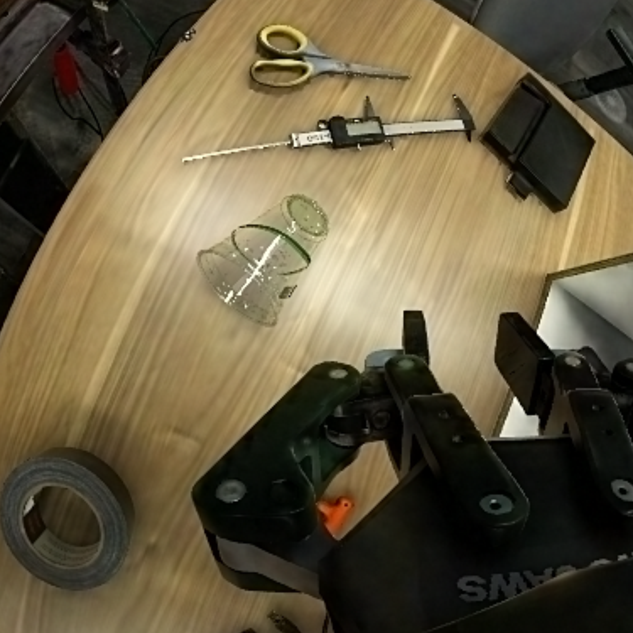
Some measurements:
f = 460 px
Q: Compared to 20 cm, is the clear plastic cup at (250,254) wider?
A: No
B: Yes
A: A
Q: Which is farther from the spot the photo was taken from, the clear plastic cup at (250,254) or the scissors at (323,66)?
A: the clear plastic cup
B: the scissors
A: B
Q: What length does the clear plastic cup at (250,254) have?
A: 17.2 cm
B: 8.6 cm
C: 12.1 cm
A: C
